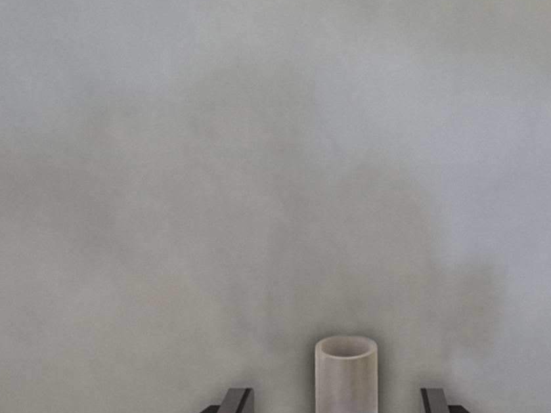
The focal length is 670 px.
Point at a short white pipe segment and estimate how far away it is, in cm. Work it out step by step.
Location: (334, 400)
Endpoints: (316, 403), (377, 403)
Size in the image = 377 - 316 = 61 px
Real size ≈ 1.9 cm
Depth = focal length * real size / size in the image = 670 * 1.9 / 61 = 20.9 cm
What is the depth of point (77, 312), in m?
0.219
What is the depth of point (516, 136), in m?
0.214
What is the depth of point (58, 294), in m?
0.219
